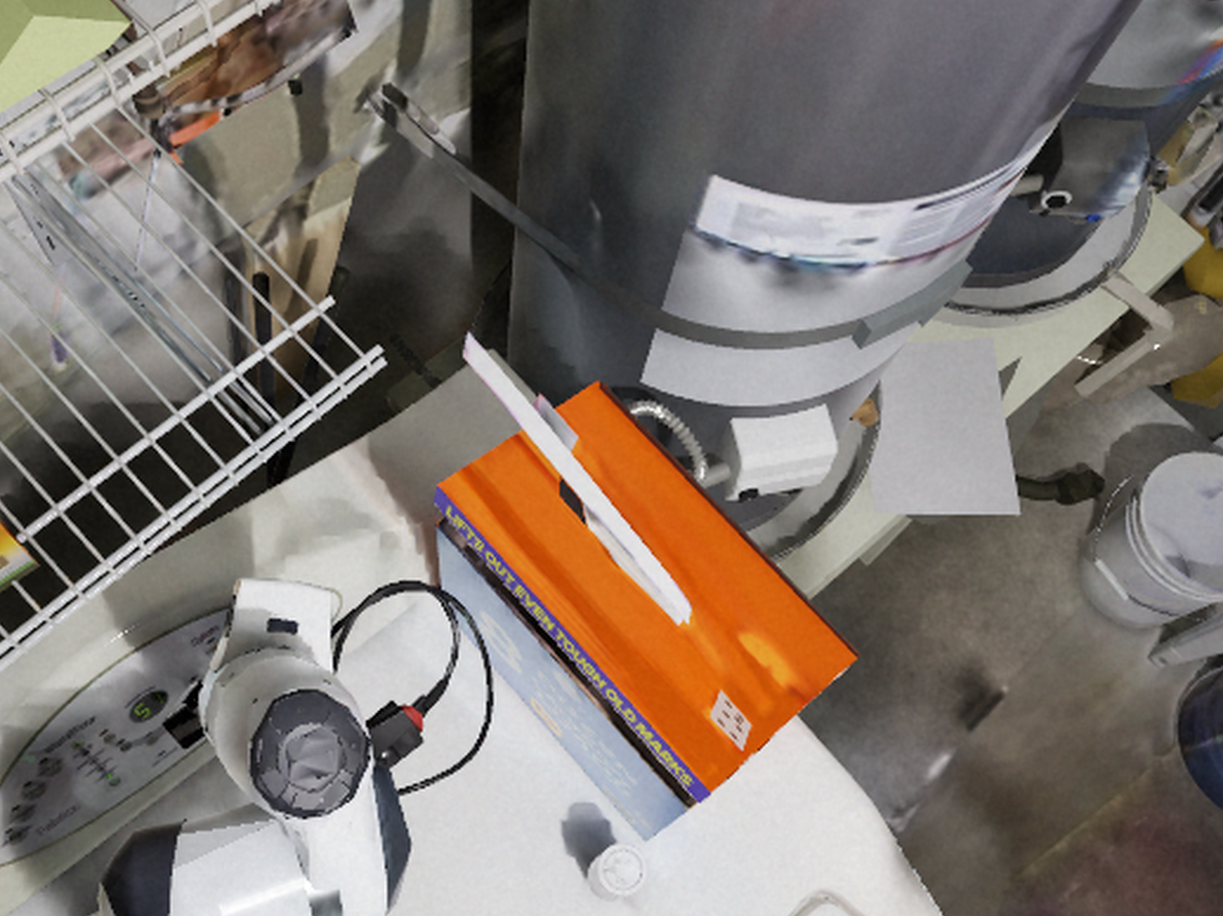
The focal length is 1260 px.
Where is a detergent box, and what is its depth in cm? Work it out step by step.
Position in the image: (603, 645)
Endpoints: (481, 458), (757, 752)
Apparent size = √((757 - 481)² + (752 - 458)²) = 403 px
Actual size ≈ 28.4 cm
Distance = focal length × actual size / apparent size = 1260 × 28.4 / 403 = 88.8 cm
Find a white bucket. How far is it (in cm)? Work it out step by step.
Position in the image: (1200, 544)
Endpoints: (1143, 479), (1213, 602)
Apparent size = √((1213 - 1143)² + (602 - 479)²) = 142 px
Actual size ≈ 22.7 cm
Distance = focal length × actual size / apparent size = 1260 × 22.7 / 142 = 201.4 cm
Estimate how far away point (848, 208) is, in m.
0.976
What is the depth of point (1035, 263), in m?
1.853
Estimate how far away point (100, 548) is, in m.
1.540
